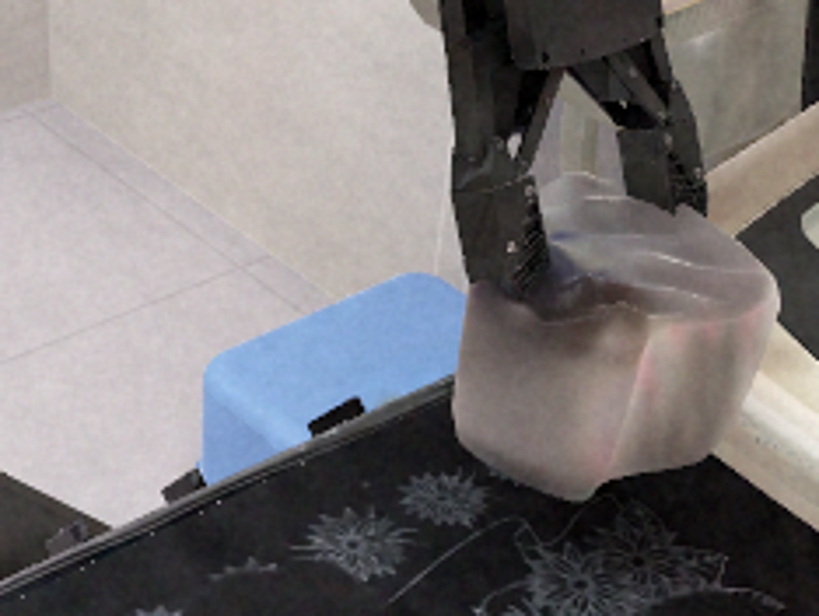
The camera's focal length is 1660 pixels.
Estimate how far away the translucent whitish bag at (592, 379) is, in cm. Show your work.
Real span ≈ 13.3 cm
Edges: (547, 493), (660, 210)
Span in the image = √((660 − 547)² + (493 − 210)²) = 305 px
Distance from the camera = focal length × real span / span in the image = 1660 × 13.3 / 305 = 72.4 cm
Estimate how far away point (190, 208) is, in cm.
261.2
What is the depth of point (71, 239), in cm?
251.6
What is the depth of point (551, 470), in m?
0.694
